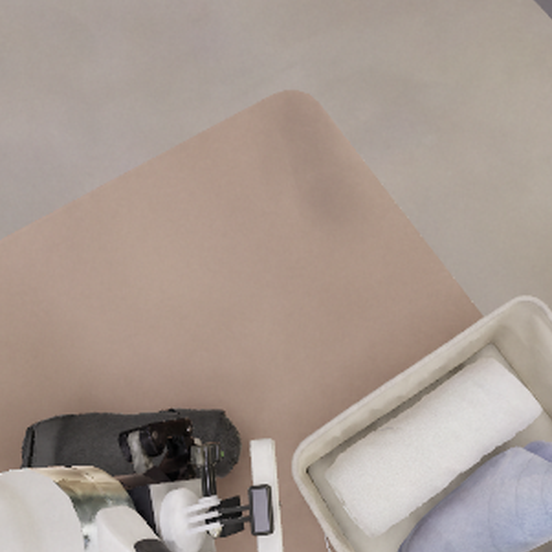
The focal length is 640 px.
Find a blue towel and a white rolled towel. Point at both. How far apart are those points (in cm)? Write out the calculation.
Blue towel: at (459, 551), depth ~ 60.2 cm
White rolled towel: at (424, 437), depth ~ 62.5 cm
Difference across the image ~ 10.5 cm
Depth difference = 62.5 - 60.2 = 2.3 cm
Straight-line distance = sqrt(difference across the image**2 + depth difference**2) = sqrt(10.5**2 + 2.3**2) = 10.7 cm
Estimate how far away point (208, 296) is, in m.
0.772
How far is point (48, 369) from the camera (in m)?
0.745
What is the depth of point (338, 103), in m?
1.911
